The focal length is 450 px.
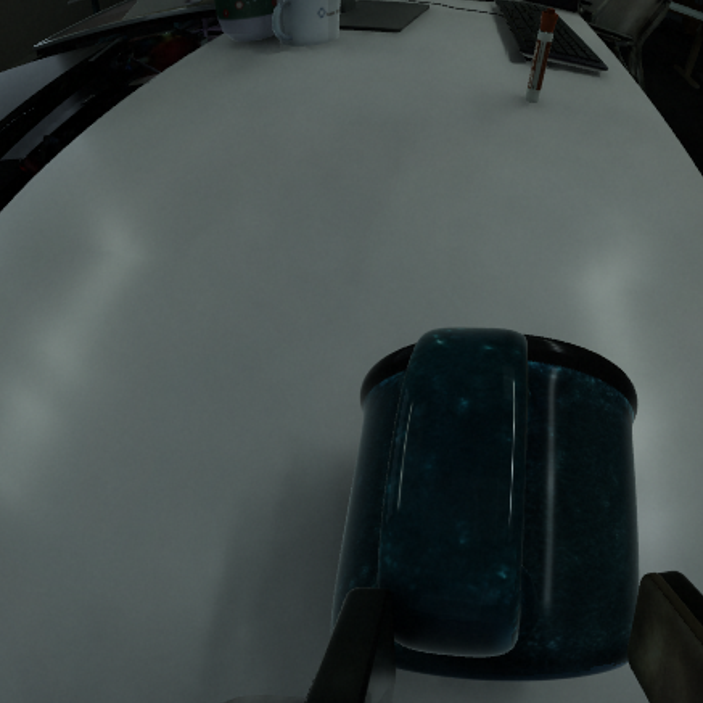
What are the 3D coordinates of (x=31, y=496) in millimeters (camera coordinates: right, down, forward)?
(-188, 83, 207)

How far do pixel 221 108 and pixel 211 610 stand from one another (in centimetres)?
49.0

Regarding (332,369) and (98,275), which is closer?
(332,369)

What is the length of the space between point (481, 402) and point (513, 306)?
0.20 m

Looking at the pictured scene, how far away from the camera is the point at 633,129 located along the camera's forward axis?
0.41 m

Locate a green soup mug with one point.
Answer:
[251, 13]

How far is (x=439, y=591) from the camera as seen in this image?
0.06m

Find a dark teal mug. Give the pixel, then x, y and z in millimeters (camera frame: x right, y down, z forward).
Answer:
(473, 423), at (21, 13, 74)

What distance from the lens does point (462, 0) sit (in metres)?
0.84

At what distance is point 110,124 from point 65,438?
0.44 metres

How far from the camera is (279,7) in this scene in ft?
1.72

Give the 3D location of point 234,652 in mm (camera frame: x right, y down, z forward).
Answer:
(-58, 128, 162)

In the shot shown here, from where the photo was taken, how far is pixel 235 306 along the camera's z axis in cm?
27.4

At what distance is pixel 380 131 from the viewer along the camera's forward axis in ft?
1.30

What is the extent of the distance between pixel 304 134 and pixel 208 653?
0.41 metres

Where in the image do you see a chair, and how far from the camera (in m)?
[616,24], 1.103 m

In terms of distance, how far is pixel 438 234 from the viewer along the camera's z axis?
0.30 meters

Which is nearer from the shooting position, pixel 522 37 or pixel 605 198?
pixel 605 198

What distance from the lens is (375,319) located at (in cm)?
26.0

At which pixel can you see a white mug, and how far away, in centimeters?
(296, 15), 55.0 centimeters

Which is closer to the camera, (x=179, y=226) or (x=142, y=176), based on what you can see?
(x=179, y=226)
